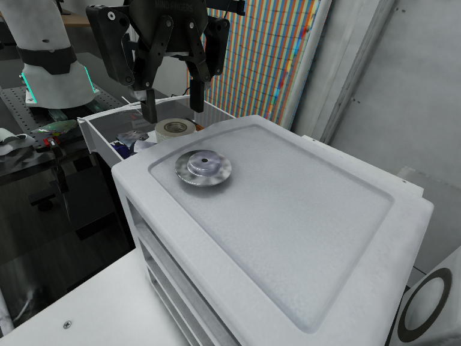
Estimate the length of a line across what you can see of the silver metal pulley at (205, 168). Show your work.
Real size ≈ 4.3 cm
Edge pixels: (174, 168), (231, 168)
Apparent size = 231 - 174 = 57 px
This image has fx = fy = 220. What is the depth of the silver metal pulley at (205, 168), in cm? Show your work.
Depth = focal length × real size / apparent size = 220 × 4.3 / 57 = 16.6 cm
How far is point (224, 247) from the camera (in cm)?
12.8
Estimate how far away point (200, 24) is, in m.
0.224
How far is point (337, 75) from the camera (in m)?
0.965
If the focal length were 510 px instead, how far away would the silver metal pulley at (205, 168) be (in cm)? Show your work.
Depth = focal length × real size / apparent size = 510 × 4.3 / 57 = 38.5 cm
